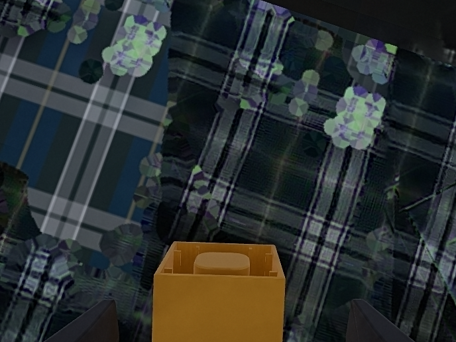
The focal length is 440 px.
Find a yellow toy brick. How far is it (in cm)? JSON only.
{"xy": [215, 282], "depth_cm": 10.3}
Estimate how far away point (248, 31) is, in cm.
14.7
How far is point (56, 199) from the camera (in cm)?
13.8
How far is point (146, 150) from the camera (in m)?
0.141
